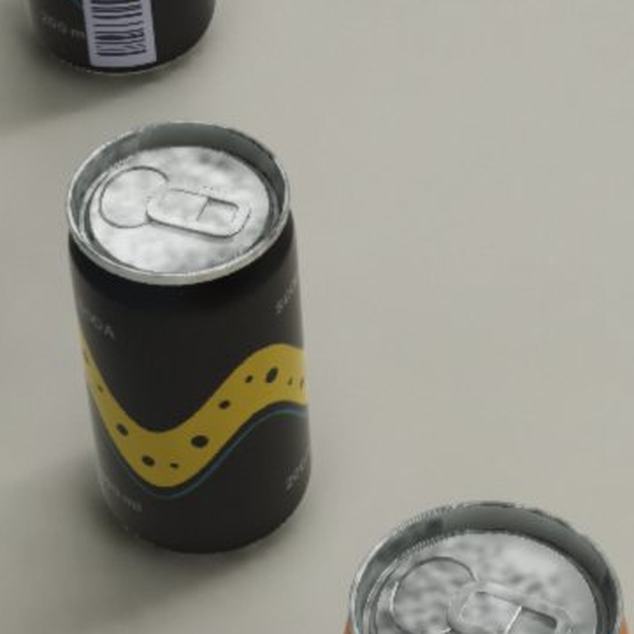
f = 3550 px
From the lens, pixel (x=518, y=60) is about 100 centimetres away.
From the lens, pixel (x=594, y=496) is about 89 centimetres away.
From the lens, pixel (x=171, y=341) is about 82 centimetres away.
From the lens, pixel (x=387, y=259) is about 95 centimetres away.
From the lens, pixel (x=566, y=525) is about 70 centimetres away.
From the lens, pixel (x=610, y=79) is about 99 centimetres away.
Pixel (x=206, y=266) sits 81 centimetres from the camera.
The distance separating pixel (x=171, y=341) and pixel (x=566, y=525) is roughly 15 centimetres.
